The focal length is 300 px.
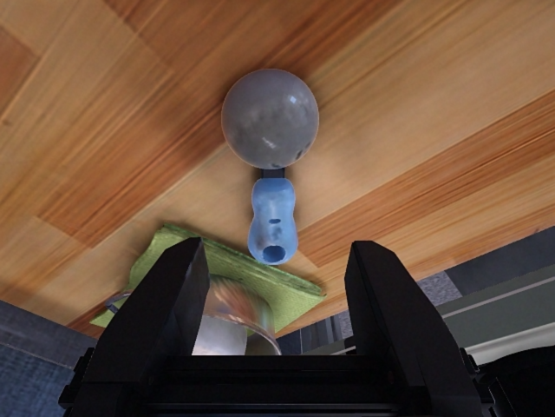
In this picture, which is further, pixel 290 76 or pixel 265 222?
pixel 265 222

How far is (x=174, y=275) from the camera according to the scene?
0.086 metres

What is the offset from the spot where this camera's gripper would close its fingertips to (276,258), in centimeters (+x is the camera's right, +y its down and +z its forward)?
(0.0, 0.3, 3.0)

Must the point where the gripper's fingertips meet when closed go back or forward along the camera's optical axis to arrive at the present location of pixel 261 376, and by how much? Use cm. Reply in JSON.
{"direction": "back", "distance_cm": 3.3}

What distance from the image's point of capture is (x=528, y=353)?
0.236 meters

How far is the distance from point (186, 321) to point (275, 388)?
0.033 meters

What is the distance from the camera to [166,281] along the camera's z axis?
0.084 metres

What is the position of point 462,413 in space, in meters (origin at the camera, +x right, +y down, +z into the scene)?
(0.037, 0.041, 0.060)

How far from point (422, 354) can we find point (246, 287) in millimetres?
110

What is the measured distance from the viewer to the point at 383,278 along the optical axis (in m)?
0.086

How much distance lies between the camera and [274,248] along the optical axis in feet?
0.464

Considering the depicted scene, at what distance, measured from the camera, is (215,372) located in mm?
73

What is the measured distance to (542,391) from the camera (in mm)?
220

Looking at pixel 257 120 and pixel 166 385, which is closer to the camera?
pixel 166 385

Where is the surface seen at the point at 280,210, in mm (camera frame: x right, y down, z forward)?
(1, 1, 122)

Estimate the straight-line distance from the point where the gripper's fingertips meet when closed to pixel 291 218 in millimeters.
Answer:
28

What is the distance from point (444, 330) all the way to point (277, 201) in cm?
7.0

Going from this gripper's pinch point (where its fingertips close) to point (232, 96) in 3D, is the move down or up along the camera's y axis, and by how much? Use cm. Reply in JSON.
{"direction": "up", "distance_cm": 5.7}

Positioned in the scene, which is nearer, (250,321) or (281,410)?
(281,410)

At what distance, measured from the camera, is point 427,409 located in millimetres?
62

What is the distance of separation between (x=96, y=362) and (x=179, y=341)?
0.022 m

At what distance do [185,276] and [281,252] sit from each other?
0.193ft

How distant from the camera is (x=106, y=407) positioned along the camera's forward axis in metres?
0.061

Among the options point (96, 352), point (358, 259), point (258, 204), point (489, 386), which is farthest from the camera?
point (489, 386)

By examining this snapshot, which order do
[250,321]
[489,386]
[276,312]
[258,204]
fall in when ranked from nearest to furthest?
[258,204] < [250,321] < [276,312] < [489,386]

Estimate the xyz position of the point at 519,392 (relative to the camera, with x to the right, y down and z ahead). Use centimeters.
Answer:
(18.5, 14.0, 23.0)
